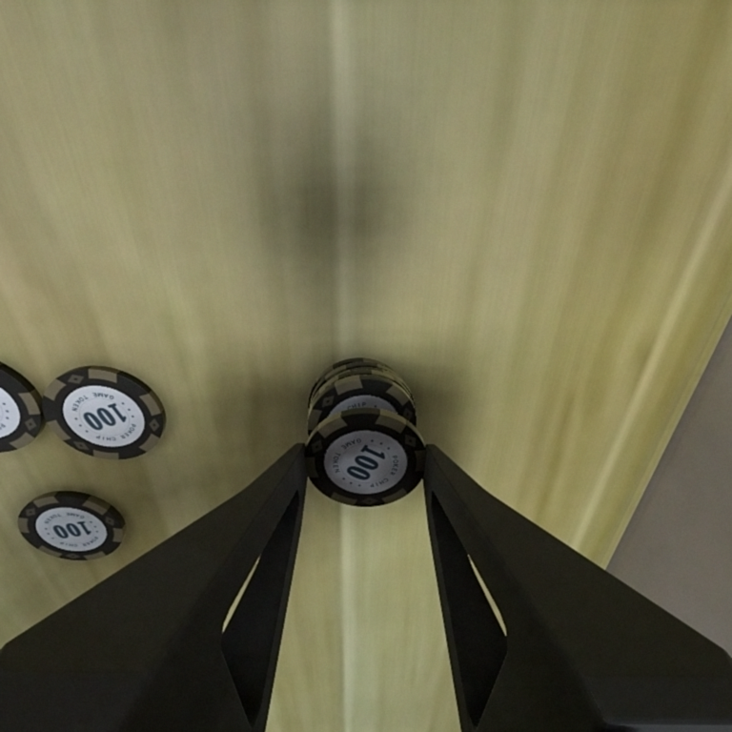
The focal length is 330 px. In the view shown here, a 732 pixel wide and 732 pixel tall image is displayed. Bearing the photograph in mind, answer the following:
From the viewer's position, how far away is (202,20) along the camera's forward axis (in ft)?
0.277

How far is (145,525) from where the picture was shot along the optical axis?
0.154 meters

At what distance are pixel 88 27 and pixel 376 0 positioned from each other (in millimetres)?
72

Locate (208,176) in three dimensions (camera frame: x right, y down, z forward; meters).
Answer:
(-0.047, -0.056, 0.099)

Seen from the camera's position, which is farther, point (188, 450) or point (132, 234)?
point (188, 450)

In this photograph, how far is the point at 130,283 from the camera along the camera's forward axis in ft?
0.358

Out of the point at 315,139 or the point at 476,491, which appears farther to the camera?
the point at 315,139

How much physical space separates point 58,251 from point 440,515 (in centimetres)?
14.0

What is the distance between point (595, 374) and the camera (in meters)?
0.145

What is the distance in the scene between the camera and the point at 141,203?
100mm

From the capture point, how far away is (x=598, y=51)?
0.096 meters

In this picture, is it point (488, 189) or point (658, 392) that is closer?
point (488, 189)

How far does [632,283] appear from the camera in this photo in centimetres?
12.8

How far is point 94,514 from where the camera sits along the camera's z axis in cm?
14.3

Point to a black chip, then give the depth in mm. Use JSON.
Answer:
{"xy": [74, 529], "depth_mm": 146}

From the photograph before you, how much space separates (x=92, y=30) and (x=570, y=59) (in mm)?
127

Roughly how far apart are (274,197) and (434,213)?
51 mm

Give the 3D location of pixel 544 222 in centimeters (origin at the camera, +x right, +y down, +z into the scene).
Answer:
(6.1, -4.9, 11.5)
